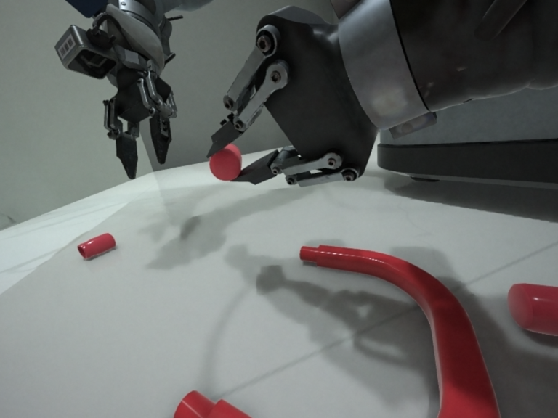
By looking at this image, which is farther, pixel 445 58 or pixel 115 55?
pixel 115 55

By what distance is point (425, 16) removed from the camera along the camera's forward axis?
0.210 feet

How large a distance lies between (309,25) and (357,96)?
0.04 metres

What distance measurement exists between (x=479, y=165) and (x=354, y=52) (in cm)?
29.6

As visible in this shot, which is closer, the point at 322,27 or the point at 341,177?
the point at 322,27

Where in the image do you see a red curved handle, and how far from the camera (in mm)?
(468, 395), 91 mm

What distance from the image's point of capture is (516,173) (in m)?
0.25

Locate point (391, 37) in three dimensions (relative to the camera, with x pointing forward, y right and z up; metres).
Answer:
(0.071, 0.037, 0.057)

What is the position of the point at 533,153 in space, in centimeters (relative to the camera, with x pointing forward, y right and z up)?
(23.0, 27.3, 6.0)

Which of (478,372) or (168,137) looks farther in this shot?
(168,137)

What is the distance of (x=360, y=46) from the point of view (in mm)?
78

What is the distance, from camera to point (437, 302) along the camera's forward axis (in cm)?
13.8

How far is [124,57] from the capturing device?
0.27 metres

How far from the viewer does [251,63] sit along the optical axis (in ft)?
0.33

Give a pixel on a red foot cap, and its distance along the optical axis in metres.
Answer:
(227, 157), 0.179 metres

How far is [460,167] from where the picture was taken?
0.29 metres

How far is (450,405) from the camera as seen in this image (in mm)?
89

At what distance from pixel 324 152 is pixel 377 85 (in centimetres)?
5.0

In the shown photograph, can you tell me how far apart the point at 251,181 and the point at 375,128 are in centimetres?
10.6
